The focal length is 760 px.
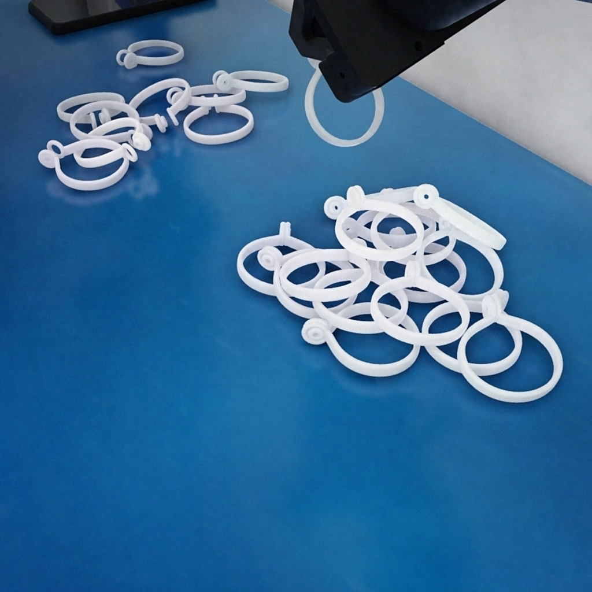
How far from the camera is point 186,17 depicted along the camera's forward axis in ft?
2.271

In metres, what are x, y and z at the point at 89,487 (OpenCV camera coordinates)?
(-0.080, 0.074, 0.295)

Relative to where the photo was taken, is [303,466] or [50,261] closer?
[303,466]

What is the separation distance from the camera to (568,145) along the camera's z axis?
469 millimetres

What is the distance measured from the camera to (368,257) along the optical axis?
1.211 feet

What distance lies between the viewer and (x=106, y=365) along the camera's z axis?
0.346 m

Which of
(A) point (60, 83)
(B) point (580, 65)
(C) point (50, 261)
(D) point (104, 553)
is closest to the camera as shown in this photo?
(D) point (104, 553)

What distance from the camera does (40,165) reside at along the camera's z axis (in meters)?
0.491

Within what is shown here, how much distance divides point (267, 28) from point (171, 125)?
19.2 cm

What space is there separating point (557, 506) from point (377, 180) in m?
0.240

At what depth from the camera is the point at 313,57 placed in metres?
0.372

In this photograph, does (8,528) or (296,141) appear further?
(296,141)

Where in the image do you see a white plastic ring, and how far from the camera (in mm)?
(132, 63), 601 mm

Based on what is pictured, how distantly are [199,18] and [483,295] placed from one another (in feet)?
1.464

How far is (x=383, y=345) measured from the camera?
1.158 ft

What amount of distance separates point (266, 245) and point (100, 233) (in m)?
0.098

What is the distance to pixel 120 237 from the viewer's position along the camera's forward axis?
1.394ft

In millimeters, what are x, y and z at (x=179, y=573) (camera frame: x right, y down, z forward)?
(-41, 97, 266)
